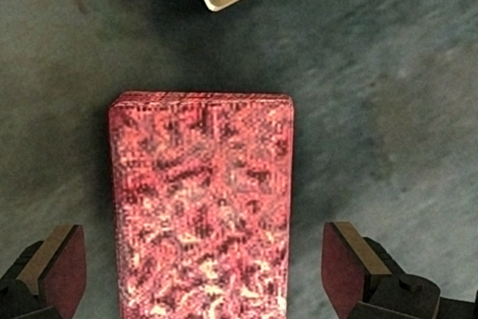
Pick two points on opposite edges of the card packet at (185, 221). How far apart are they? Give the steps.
Actual size ≈ 5.9 cm
Edge pixels: (117, 223), (289, 220)
Size in pixels = √((289 − 117)² + (223 − 220)²) = 172 px
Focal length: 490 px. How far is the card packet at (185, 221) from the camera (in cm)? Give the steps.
Distance from the camera = focal length × actual size / size in pixels = 490 × 5.9 / 172 = 16.8 cm
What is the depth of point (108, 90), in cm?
16.5
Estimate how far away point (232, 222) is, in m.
0.17
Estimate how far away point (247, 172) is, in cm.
16.2
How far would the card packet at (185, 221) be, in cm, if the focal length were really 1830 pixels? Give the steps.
Distance from the camera = focal length × actual size / size in pixels = 1830 × 5.9 / 172 = 62.8 cm
